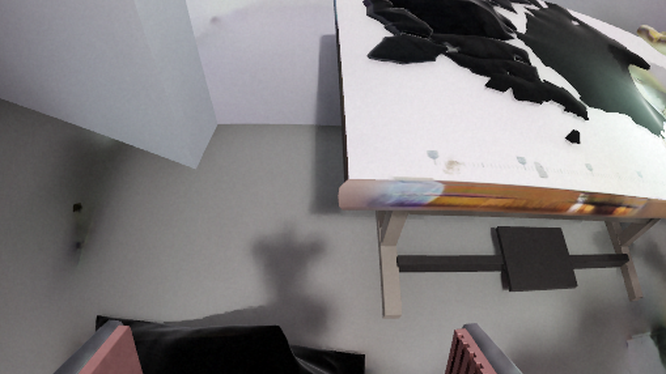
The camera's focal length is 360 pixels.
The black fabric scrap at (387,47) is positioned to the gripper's right.
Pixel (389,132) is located 28.3 centimetres from the end effector's fingertips.
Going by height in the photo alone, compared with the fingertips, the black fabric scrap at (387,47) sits higher.
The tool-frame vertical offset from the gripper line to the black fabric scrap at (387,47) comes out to 16.1 centimetres up.
